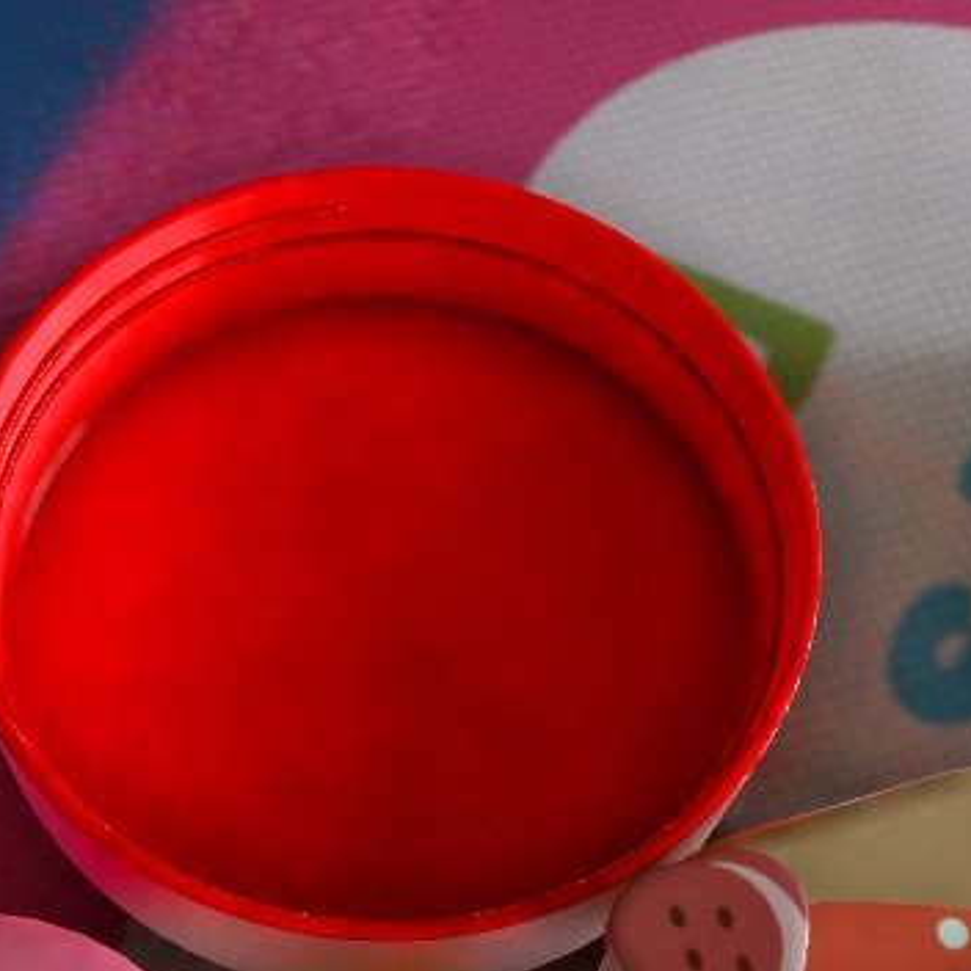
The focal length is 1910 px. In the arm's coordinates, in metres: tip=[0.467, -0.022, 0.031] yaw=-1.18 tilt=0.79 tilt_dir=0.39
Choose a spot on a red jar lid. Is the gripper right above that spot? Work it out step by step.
Red jar lid: pixel (442, 724)
Spot straight below the gripper: (361, 685)
Gap right in the picture ≈ 0.006 m
Gap up in the picture ≈ -0.004 m
Picture right, in the arm's axes = (cos(yaw), sin(yaw)) = (cos(-1.18), sin(-1.18)) = (0.381, -0.925)
Picture up, in the arm's axes = (-sin(yaw), cos(yaw)) = (0.925, 0.381)
Move = gap right × picture right + gap up × picture up = 0.006 × (0.381, -0.925) + (-0.004) × (0.925, 0.381) = (-0.001, -0.007) m
Goal = tip + move = (0.467, -0.022) + (-0.001, -0.007) = (0.466, -0.029) m
Length of the move = √((-0.001)² + (-0.007)²) = 0.007 m
Lined up (within 0.02 m)? 0.007 < 0.02, so yes
